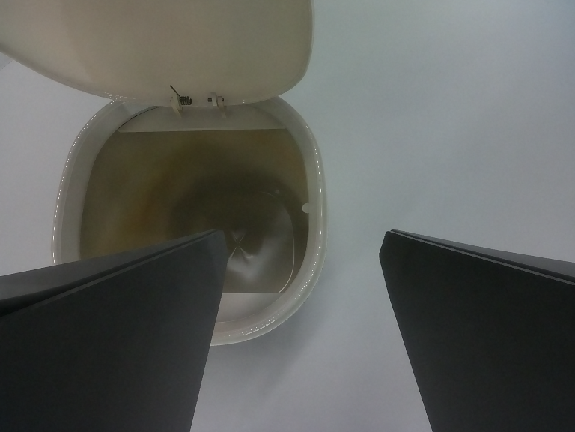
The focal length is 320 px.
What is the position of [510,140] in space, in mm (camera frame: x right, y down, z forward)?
(214, -72, 305)

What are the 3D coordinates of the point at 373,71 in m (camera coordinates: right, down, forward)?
(0.088, -0.148, 0.328)

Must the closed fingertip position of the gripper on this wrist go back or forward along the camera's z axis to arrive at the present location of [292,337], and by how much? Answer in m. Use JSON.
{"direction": "forward", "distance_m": 0.170}

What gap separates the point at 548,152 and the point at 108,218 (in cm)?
37.7

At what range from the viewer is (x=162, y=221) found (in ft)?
0.87

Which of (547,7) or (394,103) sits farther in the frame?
(547,7)

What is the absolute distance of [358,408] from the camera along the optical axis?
0.25 metres

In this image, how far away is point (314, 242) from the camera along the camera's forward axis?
14.7 centimetres

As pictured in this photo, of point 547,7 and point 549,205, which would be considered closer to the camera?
point 549,205

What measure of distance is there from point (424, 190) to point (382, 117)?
8.3 centimetres

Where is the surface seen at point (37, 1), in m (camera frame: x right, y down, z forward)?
(-0.075, -0.064, 0.095)

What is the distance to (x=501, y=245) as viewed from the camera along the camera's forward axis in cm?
28.0

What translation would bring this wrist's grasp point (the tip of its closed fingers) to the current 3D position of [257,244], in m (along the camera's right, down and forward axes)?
(-0.031, 0.017, 0.187)

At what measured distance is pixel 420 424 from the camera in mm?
247

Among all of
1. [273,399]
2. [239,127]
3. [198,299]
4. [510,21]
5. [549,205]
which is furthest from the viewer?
[510,21]

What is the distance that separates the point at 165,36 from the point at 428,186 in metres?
0.25

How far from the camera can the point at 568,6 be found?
34.4 cm

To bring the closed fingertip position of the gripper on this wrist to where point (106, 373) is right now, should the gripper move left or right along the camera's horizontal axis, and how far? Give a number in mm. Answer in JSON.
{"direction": "left", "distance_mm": 25}

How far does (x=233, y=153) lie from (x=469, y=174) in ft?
0.72

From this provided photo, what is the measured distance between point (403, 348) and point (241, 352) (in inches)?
5.25

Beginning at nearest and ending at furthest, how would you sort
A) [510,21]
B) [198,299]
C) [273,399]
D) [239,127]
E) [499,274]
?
[499,274]
[198,299]
[239,127]
[273,399]
[510,21]

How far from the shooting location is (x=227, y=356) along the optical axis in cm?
26.2

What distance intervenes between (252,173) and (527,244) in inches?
9.85

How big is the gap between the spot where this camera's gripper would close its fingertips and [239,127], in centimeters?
10.1

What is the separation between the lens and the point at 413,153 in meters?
0.30

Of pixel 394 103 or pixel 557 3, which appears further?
pixel 557 3

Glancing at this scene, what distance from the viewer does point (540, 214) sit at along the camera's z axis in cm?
28.6
